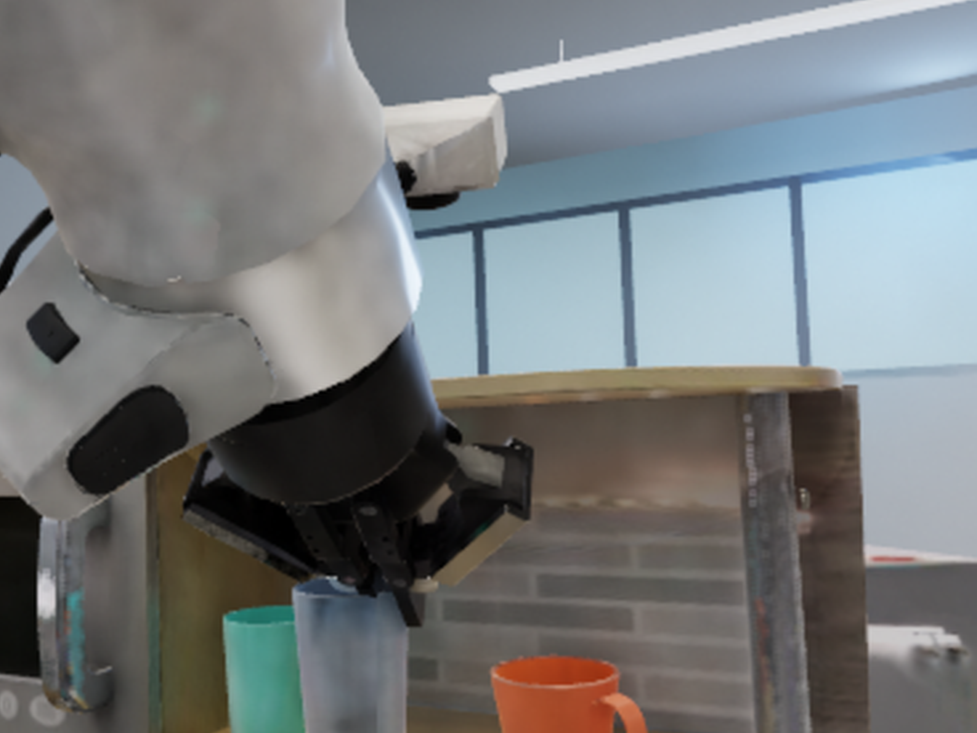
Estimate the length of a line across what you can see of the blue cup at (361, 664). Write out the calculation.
Physical size ≈ 4.3 cm
Opposite edges: (300, 670), (406, 661)
Apparent size = √((406 − 300)² + (670 − 661)²) = 106 px
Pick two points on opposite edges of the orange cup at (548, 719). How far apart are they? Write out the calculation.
Physical size ≈ 6.0 cm
Opposite edges: (502, 729), (633, 701)
Apparent size = √((633 − 502)² + (729 − 701)²) = 134 px
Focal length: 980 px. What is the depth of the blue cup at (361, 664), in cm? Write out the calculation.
Depth = focal length × physical size / apparent size = 980 × 4.3 / 106 = 39.8 cm
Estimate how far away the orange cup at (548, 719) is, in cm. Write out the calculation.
Depth = focal length × physical size / apparent size = 980 × 6.0 / 134 = 43.9 cm
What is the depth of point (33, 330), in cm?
24.6
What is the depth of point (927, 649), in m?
1.060
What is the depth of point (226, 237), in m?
0.214
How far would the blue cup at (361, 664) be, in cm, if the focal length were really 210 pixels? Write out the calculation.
Depth = focal length × physical size / apparent size = 210 × 4.3 / 106 = 8.5 cm
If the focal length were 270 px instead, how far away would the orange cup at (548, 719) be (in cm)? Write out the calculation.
Depth = focal length × physical size / apparent size = 270 × 6.0 / 134 = 12.1 cm
